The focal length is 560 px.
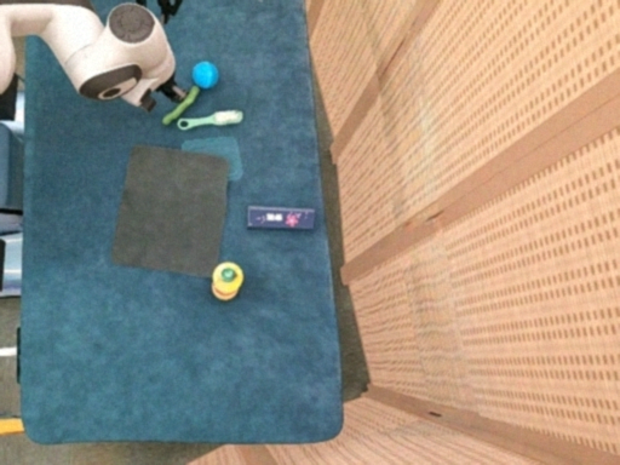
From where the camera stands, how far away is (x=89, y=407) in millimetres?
1227

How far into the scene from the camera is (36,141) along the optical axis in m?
1.324

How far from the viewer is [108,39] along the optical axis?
903mm

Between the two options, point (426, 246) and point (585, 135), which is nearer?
point (585, 135)

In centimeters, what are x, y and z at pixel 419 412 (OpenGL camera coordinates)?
(29.5, -48.3, -151.5)

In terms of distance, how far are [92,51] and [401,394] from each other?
4.177 ft

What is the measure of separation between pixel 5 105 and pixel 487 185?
132.2cm

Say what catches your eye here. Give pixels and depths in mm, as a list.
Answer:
- dark blue box [270,217]: 1349 mm
- clear blue plastic lid [204,147]: 1388 mm
- yellow dish soap bottle [224,288]: 1140 mm
- blue ball [204,69]: 1368 mm
- dark gray mat [159,210]: 1339 mm

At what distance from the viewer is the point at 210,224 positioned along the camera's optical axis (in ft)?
4.439

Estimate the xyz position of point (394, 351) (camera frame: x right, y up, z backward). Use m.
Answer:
(0.254, -0.360, -1.703)

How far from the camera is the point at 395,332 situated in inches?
65.21

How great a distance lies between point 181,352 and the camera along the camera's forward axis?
1.284m

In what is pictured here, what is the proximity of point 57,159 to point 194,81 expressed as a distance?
14.94 inches

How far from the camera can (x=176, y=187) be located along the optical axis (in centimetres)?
134.9

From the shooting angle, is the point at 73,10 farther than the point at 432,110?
No

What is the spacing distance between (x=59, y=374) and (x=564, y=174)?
108.0 cm

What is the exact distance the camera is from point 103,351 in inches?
49.42

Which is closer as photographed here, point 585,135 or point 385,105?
point 585,135
